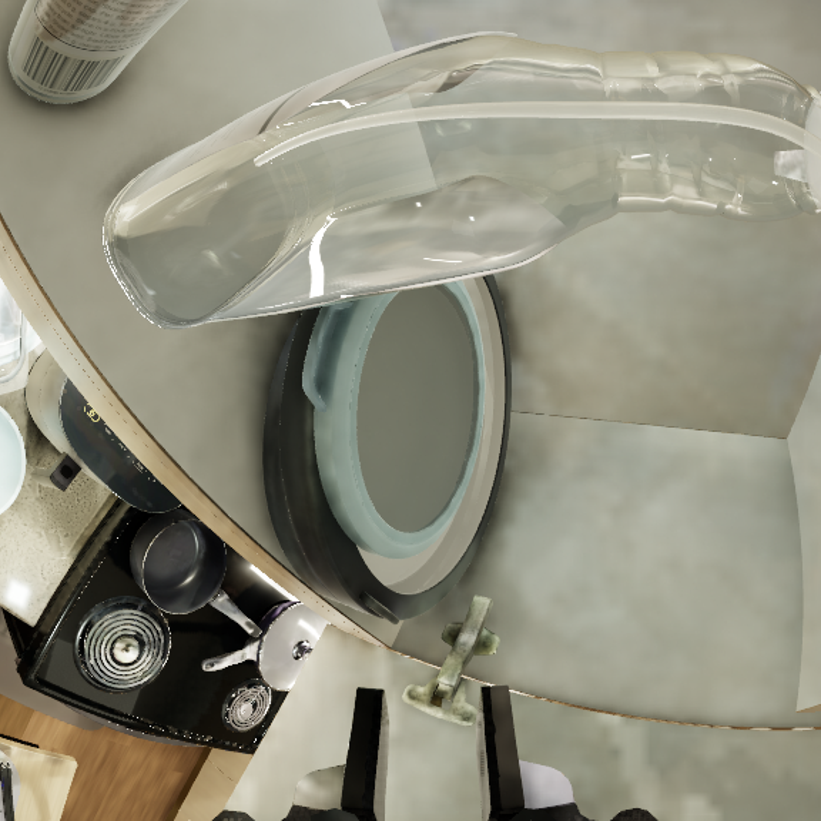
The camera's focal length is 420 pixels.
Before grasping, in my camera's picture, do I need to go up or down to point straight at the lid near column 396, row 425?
Move up in the image.
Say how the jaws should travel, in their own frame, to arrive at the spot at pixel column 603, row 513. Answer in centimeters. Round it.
In the end effector's own frame, reaching the spot at pixel column 603, row 513 takes a move of 16 cm right, 10 cm down and 26 cm forward.
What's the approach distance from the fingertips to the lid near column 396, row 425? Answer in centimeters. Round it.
Approx. 14 cm.
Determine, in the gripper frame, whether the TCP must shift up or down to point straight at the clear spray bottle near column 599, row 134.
To aim directly at the clear spray bottle near column 599, row 134, the end effector must shift, in its own frame, up.
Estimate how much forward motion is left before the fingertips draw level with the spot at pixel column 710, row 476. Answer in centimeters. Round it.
Around 25 cm forward.
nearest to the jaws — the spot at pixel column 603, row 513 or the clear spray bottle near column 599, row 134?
The clear spray bottle near column 599, row 134 is closer.
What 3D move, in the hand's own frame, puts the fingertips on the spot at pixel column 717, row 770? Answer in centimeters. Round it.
Approximately 20 cm right, 19 cm down and 2 cm forward.
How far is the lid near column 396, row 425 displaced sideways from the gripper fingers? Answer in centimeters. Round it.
2 cm left, roughly.
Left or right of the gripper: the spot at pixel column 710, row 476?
For the spot at pixel column 710, row 476, it's right.
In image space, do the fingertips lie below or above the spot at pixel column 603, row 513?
The fingertips appear below the spot at pixel column 603, row 513 in the shot.
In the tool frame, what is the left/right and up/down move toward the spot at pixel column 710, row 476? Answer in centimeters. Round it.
In the gripper's frame, pointing the fingers straight at the spot at pixel column 710, row 476 calls for a shift of 28 cm right and 6 cm down.
